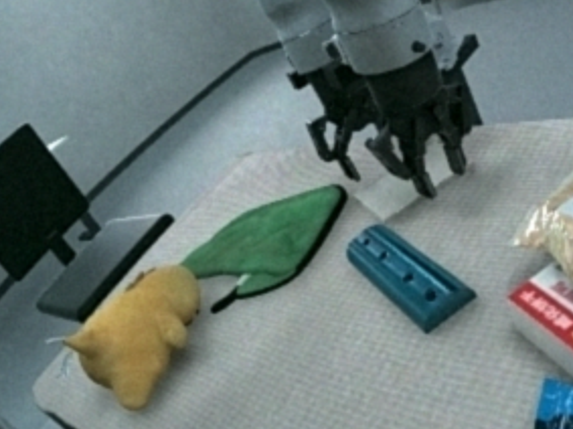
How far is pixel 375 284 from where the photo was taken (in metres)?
0.55

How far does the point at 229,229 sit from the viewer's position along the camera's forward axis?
804 millimetres

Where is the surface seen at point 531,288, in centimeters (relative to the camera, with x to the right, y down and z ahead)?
(18.9, 5.4, 38.8)

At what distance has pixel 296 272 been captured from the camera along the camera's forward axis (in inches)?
25.30

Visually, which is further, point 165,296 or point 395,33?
point 165,296

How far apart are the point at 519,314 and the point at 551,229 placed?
0.234ft

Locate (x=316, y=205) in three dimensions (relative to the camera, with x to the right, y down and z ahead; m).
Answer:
(0.041, -0.012, 0.729)

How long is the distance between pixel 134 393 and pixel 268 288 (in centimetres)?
20.1

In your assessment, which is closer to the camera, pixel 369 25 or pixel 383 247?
pixel 369 25

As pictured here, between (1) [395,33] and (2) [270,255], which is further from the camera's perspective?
(2) [270,255]

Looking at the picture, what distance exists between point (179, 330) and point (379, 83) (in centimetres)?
34.7

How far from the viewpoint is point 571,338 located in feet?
1.09

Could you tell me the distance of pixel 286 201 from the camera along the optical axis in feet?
2.58

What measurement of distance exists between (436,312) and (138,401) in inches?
13.72

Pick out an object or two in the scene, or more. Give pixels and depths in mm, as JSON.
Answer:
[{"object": "green cloth", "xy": [270, 247], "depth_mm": 703}, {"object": "yellow plush toy", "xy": [110, 349], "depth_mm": 579}, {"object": "teal long block", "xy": [387, 249], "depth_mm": 551}]

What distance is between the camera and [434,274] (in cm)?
48.6

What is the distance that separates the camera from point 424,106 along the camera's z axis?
55.3cm

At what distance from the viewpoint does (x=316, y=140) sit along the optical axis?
0.69m
